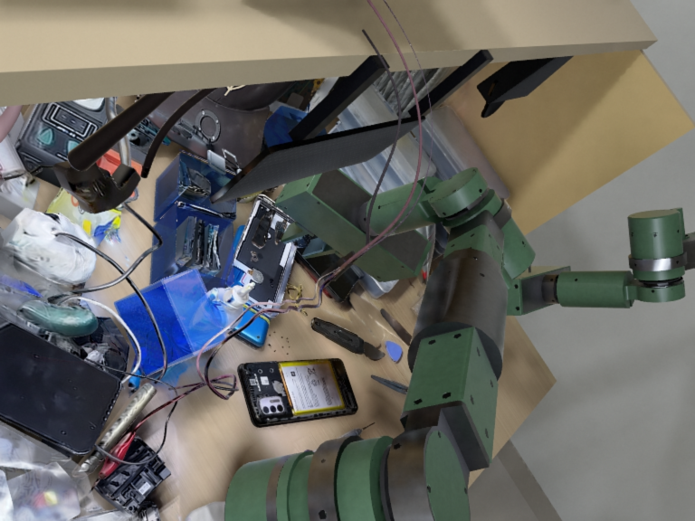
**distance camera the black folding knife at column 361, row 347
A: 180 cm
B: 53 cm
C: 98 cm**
C

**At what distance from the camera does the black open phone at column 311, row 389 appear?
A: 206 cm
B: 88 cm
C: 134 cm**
B

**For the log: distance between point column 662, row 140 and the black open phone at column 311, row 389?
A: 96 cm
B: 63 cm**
B

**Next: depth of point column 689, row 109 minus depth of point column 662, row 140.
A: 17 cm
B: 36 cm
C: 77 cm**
C

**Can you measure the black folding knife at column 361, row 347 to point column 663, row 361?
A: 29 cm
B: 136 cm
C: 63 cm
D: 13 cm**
B

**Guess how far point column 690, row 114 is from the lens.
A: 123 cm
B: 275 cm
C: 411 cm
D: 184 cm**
D

